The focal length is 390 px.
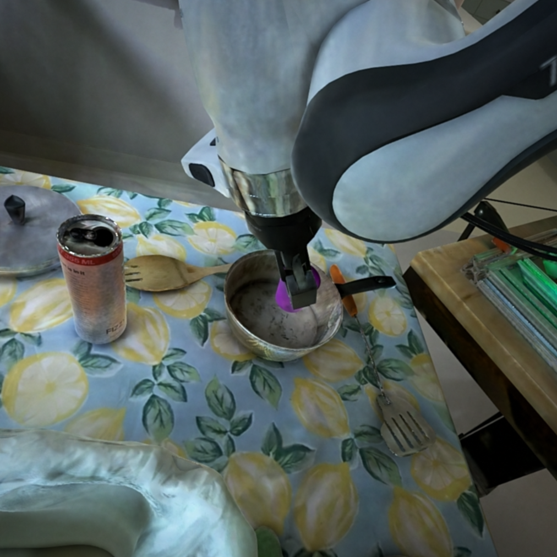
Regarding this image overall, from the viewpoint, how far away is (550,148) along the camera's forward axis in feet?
0.55

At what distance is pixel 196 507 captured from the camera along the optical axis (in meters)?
0.20

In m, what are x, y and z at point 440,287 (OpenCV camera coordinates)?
(0.257, 0.014, 0.621)

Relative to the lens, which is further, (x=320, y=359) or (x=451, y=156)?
(x=320, y=359)

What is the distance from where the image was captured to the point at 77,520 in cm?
26.6

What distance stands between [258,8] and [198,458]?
0.39 meters

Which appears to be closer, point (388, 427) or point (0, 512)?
point (0, 512)

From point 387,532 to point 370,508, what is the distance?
0.03 meters

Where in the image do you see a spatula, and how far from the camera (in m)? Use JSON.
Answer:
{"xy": [393, 403], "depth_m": 0.505}

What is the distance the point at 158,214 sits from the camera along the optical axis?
614 millimetres

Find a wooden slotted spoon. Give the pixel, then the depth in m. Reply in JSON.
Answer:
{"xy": [169, 274], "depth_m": 0.534}

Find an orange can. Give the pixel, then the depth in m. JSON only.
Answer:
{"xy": [85, 267], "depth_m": 0.348}

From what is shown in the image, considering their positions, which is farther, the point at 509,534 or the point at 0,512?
the point at 509,534

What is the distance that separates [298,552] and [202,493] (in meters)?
0.24

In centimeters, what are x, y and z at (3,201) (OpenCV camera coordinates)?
(-36.2, -10.1, 51.3)

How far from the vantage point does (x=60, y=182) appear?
596 mm

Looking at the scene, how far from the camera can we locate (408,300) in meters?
0.65

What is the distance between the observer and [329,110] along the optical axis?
175mm

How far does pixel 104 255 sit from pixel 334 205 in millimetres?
238

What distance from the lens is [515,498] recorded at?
4.310 feet
